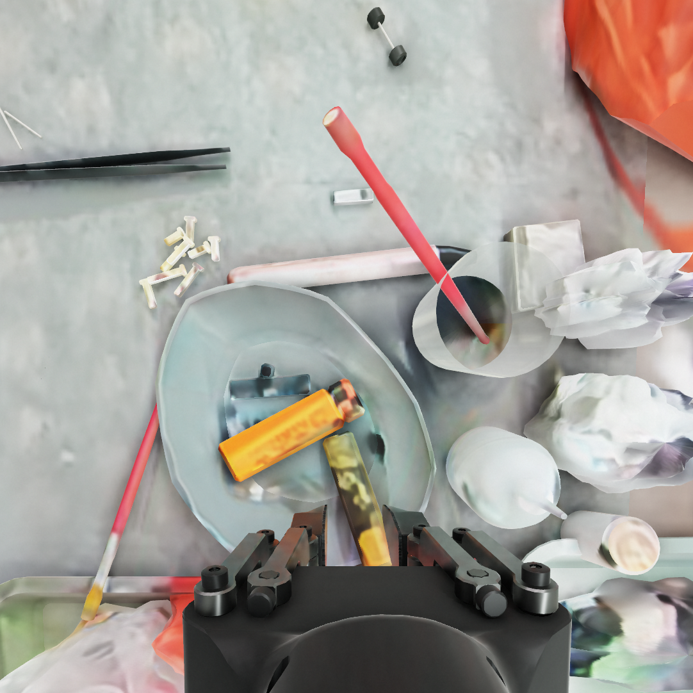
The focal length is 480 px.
Looking through the wrist camera, the vertical separation between the gripper's forward line and the clear cup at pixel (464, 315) is 9 cm up.
The remaining forward travel before the fingers are even with the orange lighter at pixel (285, 435) is 3 cm.
The remaining forward travel before the fingers are even with the surface at (123, 74) is 5 cm.
